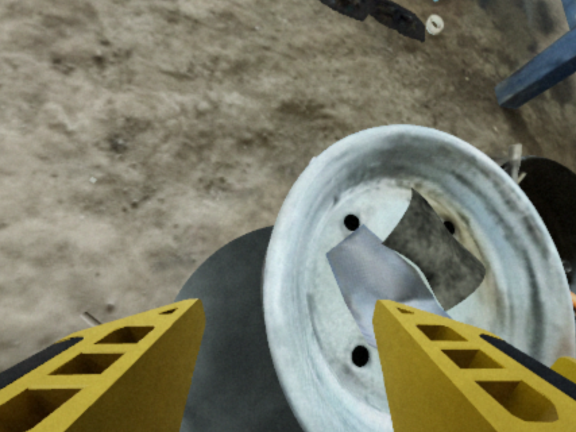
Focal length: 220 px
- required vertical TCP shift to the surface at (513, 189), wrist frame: Up 1.0 inches.
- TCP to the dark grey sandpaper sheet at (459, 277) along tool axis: 1.9 inches.
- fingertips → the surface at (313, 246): 2.1 inches.
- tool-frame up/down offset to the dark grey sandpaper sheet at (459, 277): Down 1.1 inches.
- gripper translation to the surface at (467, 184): Right 5.1 inches; up 1.0 inches; forward 3.5 inches.
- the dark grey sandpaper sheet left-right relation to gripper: Right.
